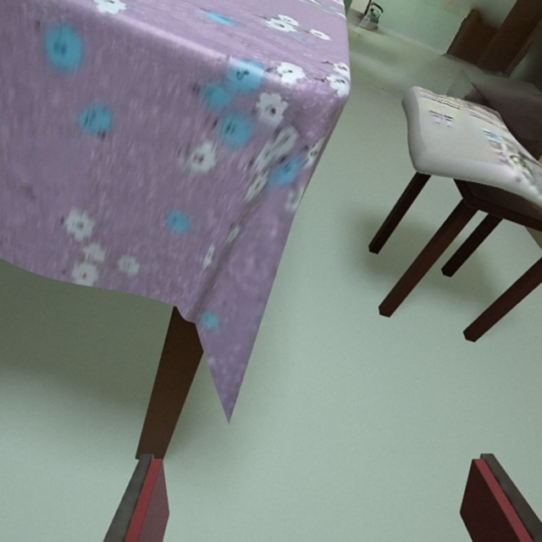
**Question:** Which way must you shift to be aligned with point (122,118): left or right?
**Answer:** left

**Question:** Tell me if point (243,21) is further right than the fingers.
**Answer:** No.

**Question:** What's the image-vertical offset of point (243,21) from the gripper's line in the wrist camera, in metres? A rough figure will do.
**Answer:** up: 0.17

